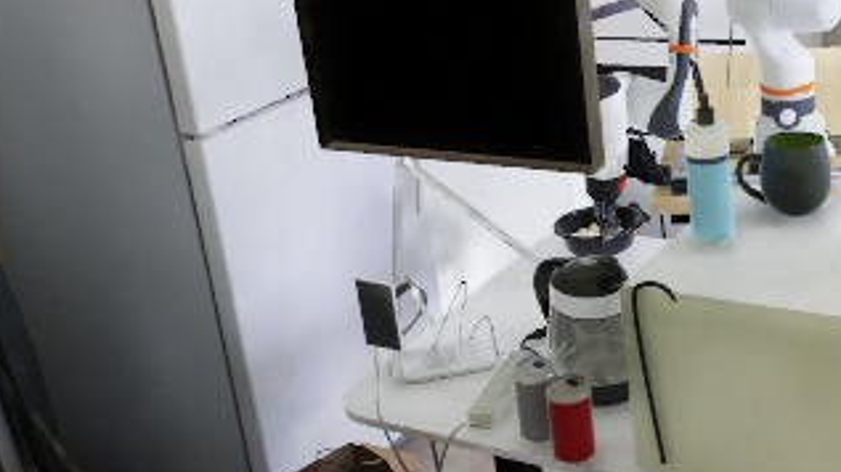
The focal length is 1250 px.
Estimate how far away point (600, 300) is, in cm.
193.9
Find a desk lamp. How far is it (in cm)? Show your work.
Location: (407, 367)
Edge pixels: (387, 370), (490, 352)
Size in pixels = sqrt((490 - 387)^2 + (370 - 352)^2) = 105 px
Physical size: about 18.0 cm
Distance from the camera = focal length * physical size / size in pixels = 1250 * 18.0 / 105 = 214.3 cm
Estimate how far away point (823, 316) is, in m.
1.562
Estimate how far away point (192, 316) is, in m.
2.795
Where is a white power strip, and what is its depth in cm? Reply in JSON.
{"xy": [497, 401], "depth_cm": 198.8}
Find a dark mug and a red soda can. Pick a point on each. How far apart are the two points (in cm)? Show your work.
Dark mug: at (786, 192), depth: about 181.7 cm
Red soda can: at (571, 422), depth: about 182.1 cm
Difference across the image: about 45.7 cm
Depth difference = 182.1 - 181.7 = 0.4 cm
Total distance = sqrt(difference across the image^2 + depth difference^2) = sqrt(45.7^2 + 0.4^2) = 45.7 cm
